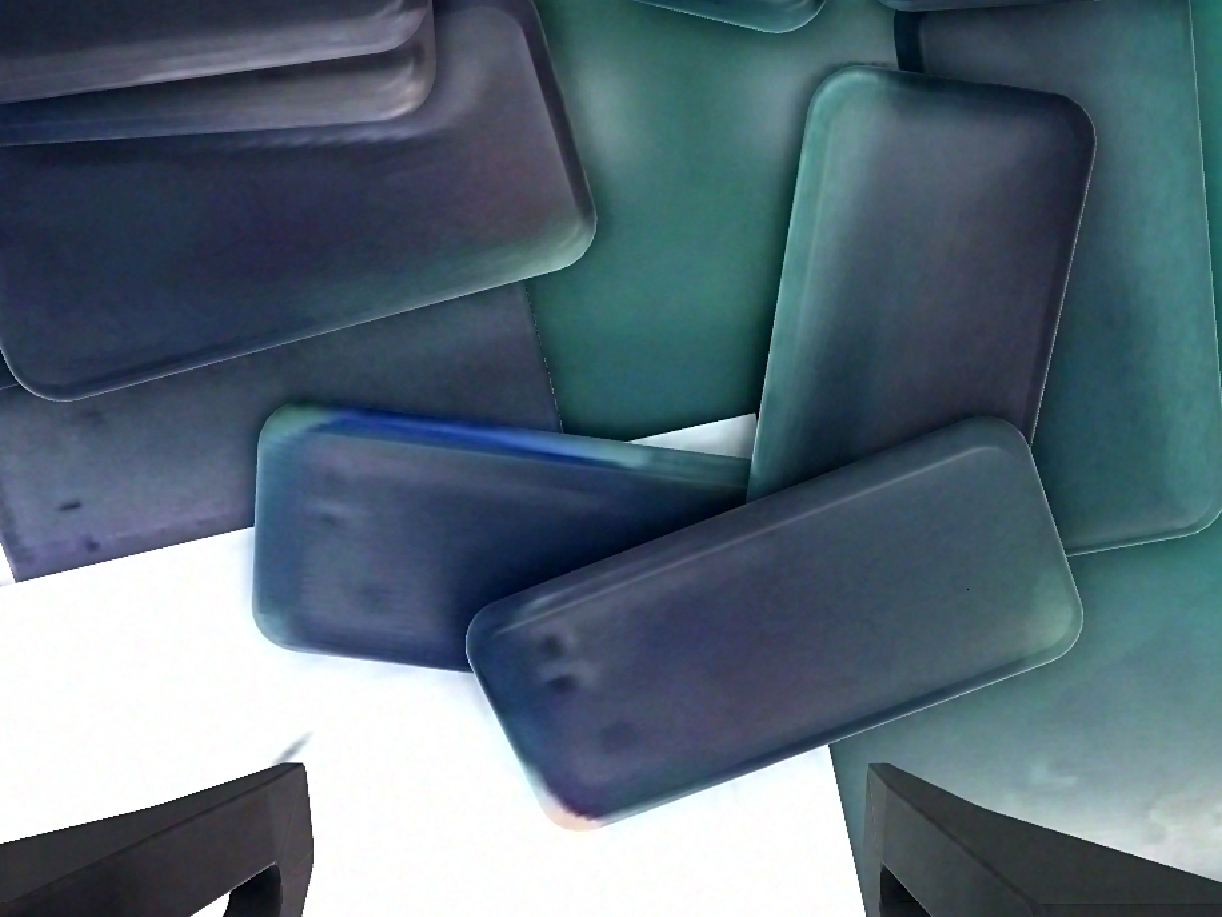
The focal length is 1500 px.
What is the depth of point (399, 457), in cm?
30.5
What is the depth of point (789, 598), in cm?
29.9
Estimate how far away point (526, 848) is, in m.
0.34
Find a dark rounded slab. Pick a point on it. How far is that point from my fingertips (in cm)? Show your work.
Where the fingertips would meet: at (588, 809), depth ≈ 18.8 cm
Dark rounded slab: at (778, 664), depth ≈ 30.3 cm
Ahead = object depth − fingertip depth = 30.3 − 18.8 = 11.5 cm
Right of the fingertips ≈ 3.1 cm
Down from the fingertips ≈ -0.7 cm
Total distance = √(ahead² + right² + down²) = √(11.5² + 3.1² + (-0.7)²) = 11.9 cm
